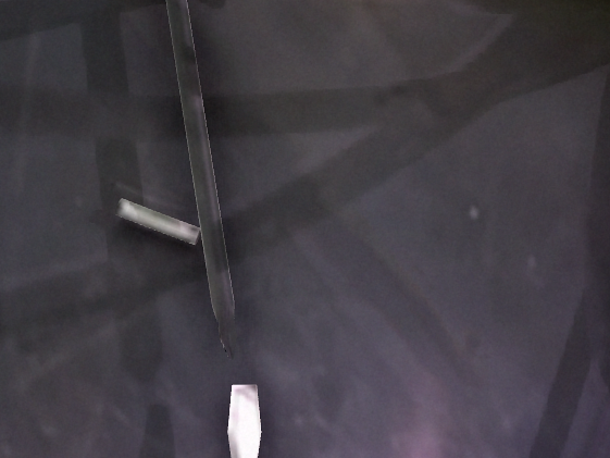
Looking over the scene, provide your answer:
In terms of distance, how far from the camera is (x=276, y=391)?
0.421 feet

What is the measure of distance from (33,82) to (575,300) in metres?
0.12

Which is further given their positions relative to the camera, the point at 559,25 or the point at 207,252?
the point at 559,25

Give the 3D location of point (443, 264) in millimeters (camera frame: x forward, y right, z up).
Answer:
(134, 28, -7)

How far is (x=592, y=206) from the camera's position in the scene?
138 mm

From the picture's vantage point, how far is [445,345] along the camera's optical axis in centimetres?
13.2

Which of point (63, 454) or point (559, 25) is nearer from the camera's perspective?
point (63, 454)

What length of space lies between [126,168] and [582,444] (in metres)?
0.10

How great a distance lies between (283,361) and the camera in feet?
0.42

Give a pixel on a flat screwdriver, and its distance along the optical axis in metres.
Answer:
(246, 401), 0.117 metres

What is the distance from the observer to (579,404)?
0.431 ft

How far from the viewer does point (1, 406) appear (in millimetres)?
125

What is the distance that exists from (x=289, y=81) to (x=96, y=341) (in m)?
0.07

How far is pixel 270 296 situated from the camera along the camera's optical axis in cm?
13.1

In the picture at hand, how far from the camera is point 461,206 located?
0.14 m

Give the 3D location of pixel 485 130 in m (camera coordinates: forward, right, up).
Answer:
(0.140, 0.037, 0.020)

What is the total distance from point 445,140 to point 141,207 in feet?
0.21
